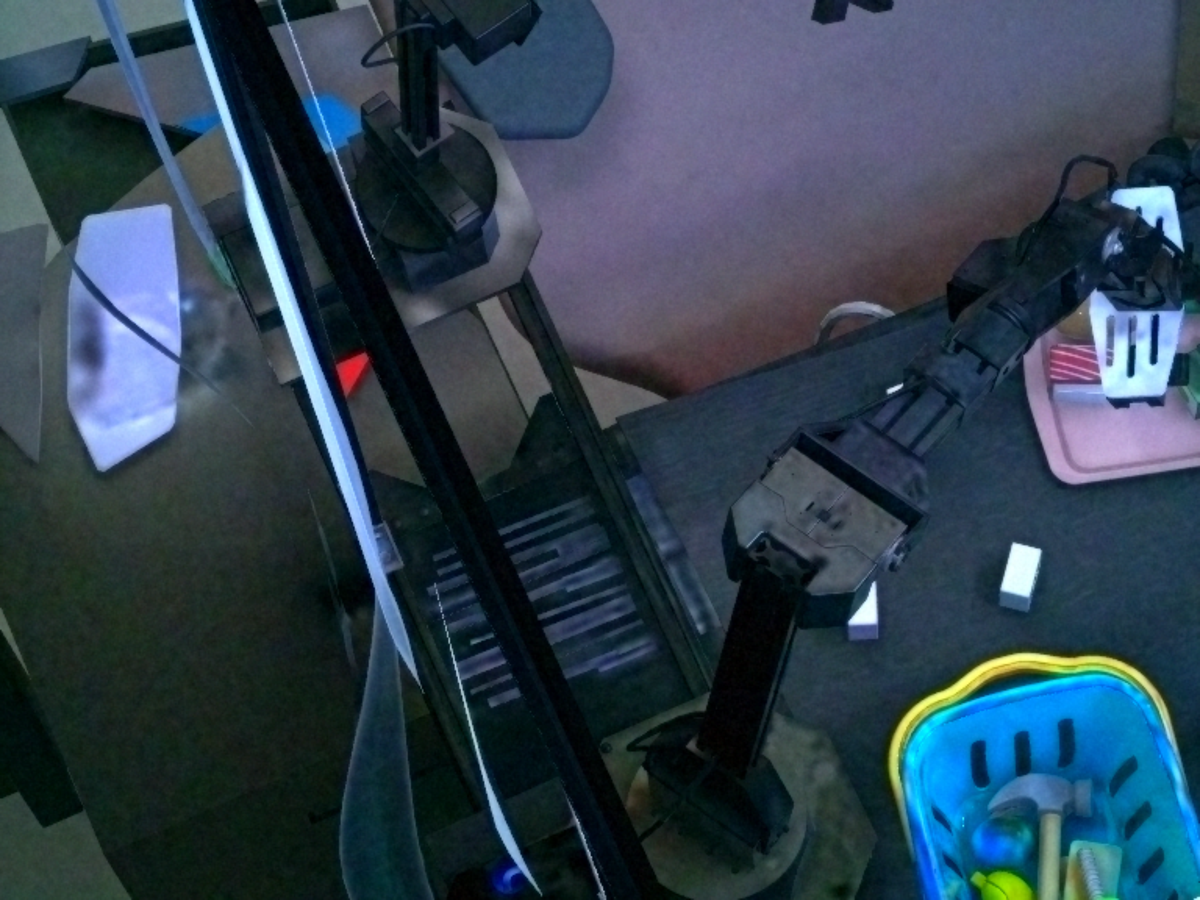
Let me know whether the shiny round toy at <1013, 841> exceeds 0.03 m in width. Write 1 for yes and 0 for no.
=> 1
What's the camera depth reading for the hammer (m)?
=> 3.31
